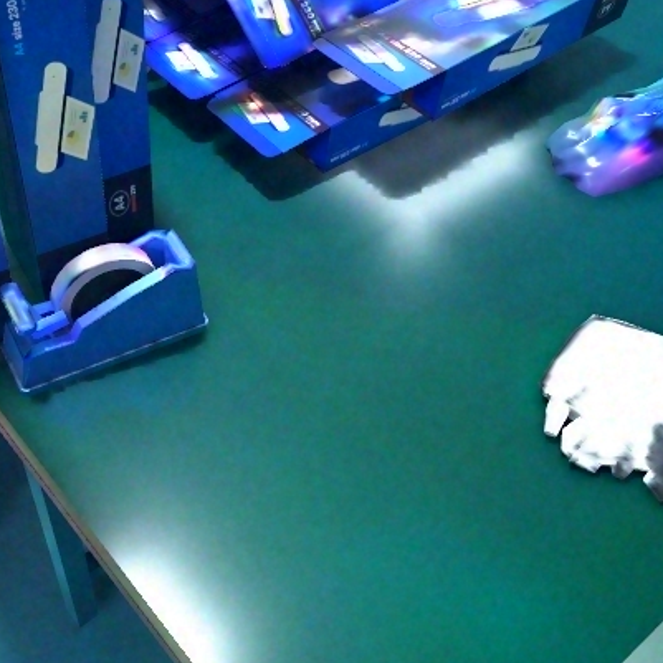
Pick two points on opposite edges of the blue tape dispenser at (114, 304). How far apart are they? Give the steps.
True size ≈ 20.2 cm
Endpoints: (0, 346), (198, 274)
Size in the image = √((198 - 0)² + (346 - 274)²) = 211 px
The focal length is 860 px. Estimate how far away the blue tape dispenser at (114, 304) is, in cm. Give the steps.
Distance = focal length · true size / size in the image = 860 · 20.2 / 211 = 82.3 cm
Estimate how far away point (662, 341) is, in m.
0.83
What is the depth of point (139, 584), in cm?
68.8
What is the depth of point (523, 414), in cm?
79.9
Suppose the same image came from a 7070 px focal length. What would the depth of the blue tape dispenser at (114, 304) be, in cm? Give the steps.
Distance = focal length · true size / size in the image = 7070 · 20.2 / 211 = 676.8 cm
